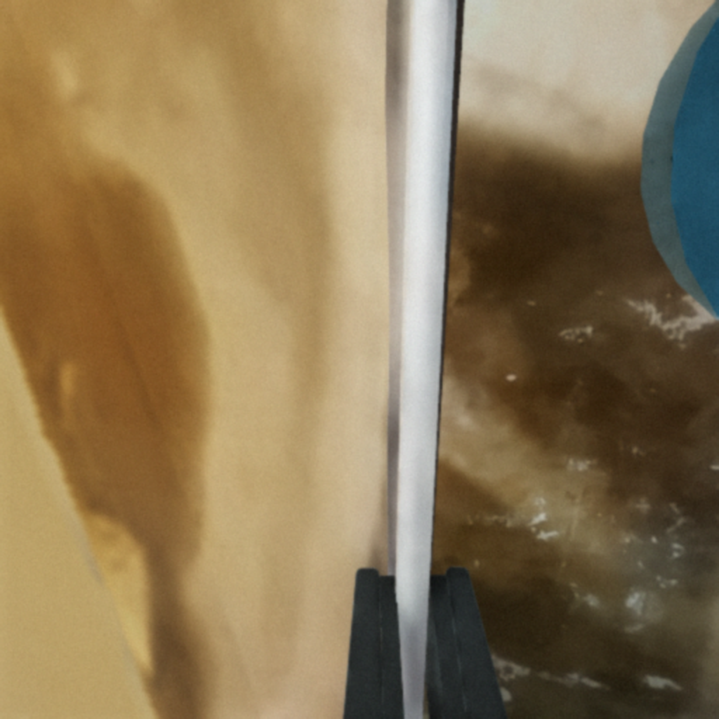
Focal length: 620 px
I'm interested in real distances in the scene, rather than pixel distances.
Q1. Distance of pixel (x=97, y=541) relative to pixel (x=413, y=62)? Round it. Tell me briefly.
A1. Best guess: 13 cm.

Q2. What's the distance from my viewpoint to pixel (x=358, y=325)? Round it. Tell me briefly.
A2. Approximately 11 cm.

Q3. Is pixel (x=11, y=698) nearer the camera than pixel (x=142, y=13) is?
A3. Nope

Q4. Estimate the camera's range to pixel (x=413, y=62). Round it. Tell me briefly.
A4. The depth is 8 cm.

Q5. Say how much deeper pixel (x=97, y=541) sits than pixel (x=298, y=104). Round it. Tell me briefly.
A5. 4 cm farther.

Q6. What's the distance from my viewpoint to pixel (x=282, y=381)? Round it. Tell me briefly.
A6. Close to 12 cm.

